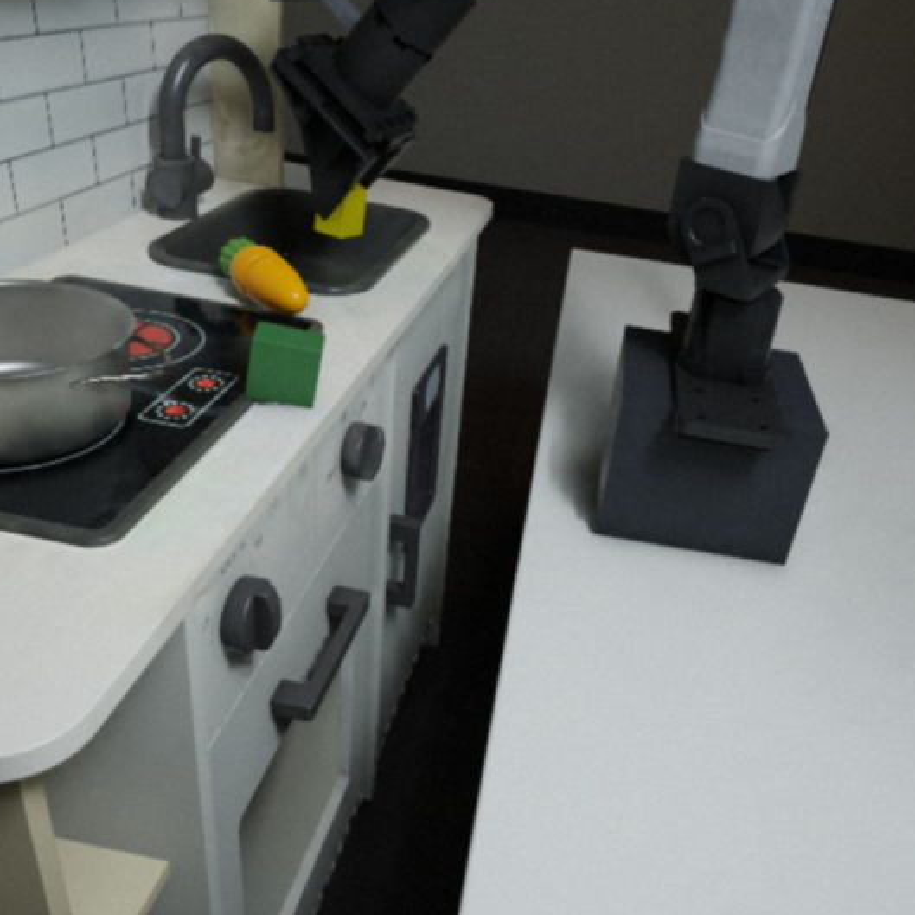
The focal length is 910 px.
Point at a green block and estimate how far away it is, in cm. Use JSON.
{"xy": [270, 372], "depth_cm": 52.0}
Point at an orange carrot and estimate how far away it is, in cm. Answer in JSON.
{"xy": [262, 281], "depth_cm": 62.5}
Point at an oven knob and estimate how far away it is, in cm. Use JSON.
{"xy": [255, 606], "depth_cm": 46.6}
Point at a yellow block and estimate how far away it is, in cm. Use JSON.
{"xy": [343, 218], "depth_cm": 75.2}
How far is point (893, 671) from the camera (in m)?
0.581
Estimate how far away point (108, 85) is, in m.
0.714
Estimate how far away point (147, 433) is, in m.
0.480
